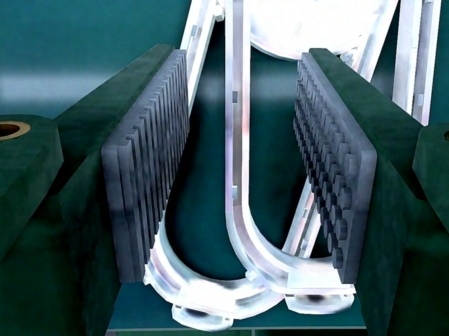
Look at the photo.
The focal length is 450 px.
**Question:** By how much should the gripper move forward to bring its tips level with point x=222, y=249?
**Answer:** ~0.029 m

**Question:** Tell me how far into the scene point x=401, y=3 sits, measured from the camera.
**Answer:** ~0.143 m

**Question:** How much should the claw move across and up or down to aim at point x=222, y=249?
**Answer:** left: 0.009 m, then down: 0.070 m

**Question:** vertical distance from gripper axis to point x=401, y=3 (end-effector frame)?
**Answer:** up: 0.019 m

**Question:** Determine the left-right offset of point x=401, y=3 from the fingertips.
**Answer:** right: 0.051 m

